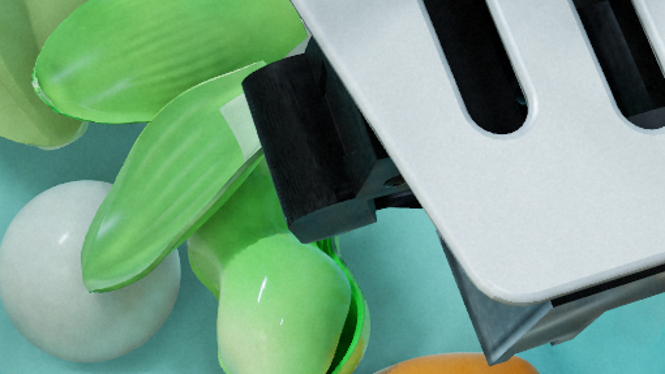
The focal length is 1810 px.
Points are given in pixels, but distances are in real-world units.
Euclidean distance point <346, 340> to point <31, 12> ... 0.092 meters
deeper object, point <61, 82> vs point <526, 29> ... Point <61, 82>
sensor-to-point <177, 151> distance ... 0.359 meters
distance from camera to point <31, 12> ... 0.369 meters
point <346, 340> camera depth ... 0.362 meters
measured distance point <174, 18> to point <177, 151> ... 0.027 meters
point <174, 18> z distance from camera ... 0.364 meters
